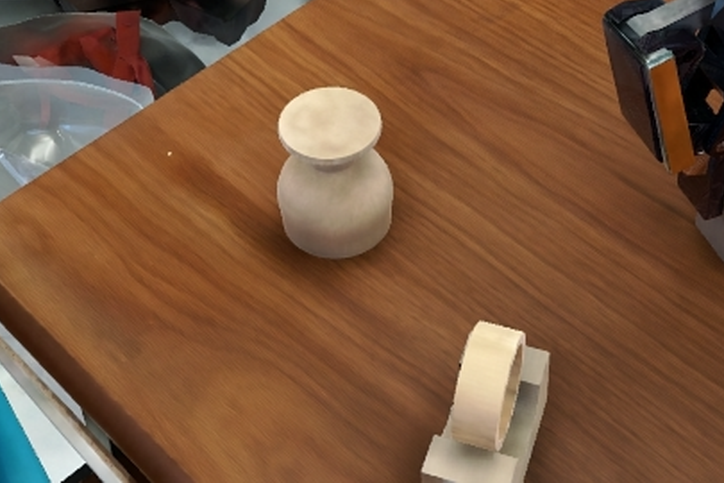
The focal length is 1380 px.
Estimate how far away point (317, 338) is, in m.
0.54
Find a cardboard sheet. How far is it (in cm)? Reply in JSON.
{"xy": [93, 453], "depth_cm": 33.0}
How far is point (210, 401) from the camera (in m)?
0.52
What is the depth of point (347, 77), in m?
0.65
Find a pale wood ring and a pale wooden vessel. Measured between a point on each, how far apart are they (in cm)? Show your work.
Pale wood ring: at (497, 353), depth ≈ 45.1 cm
Pale wooden vessel: at (319, 183), depth ≈ 55.3 cm
Gap in the image plane ≈ 7.1 cm
Depth gap = 55.3 - 45.1 = 10.2 cm
Distance = sqrt(gap in the image plane^2 + depth gap^2) = sqrt(7.1^2 + 10.2^2) = 12.4 cm
